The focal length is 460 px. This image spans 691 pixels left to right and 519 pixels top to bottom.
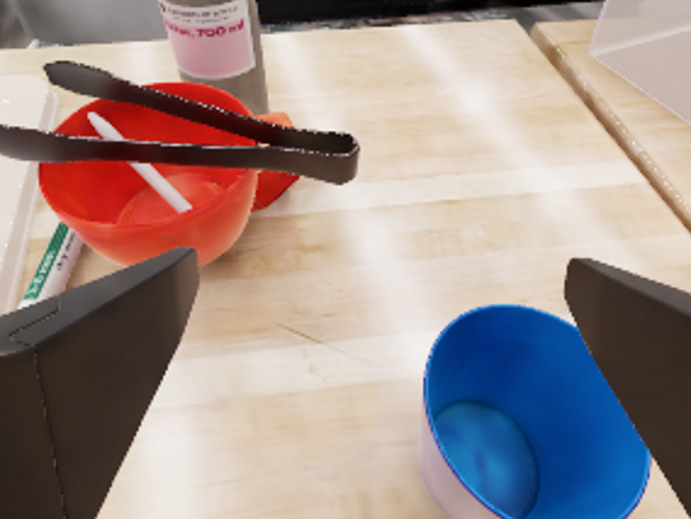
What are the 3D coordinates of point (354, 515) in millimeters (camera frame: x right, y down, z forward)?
(3, 119, 261)

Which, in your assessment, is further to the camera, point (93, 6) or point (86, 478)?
point (93, 6)

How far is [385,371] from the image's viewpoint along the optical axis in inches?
11.78

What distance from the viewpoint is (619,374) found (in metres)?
0.10

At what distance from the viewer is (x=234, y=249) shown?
1.120 feet

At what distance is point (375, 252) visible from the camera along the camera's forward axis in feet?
1.13

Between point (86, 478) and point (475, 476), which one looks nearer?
point (86, 478)

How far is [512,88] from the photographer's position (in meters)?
0.46

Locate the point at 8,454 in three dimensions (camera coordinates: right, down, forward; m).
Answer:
(-0.041, 0.022, 0.060)

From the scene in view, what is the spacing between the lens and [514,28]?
52.4 cm

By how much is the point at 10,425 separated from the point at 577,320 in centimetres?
10.4

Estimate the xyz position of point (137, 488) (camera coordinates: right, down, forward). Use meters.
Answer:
(-0.109, 0.110, 0.263)

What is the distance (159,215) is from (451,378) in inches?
9.47

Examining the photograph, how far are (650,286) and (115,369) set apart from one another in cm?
9.6

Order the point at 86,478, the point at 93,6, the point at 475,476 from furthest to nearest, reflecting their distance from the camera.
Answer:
the point at 93,6 > the point at 475,476 > the point at 86,478

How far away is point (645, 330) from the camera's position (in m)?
0.09

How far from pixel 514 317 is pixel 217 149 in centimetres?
17.7

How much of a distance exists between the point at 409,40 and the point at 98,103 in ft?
1.15

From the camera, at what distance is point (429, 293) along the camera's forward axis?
32.8 centimetres

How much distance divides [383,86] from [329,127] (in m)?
0.09

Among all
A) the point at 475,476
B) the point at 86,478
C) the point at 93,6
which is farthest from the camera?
the point at 93,6

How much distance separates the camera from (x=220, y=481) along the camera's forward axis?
0.27 m
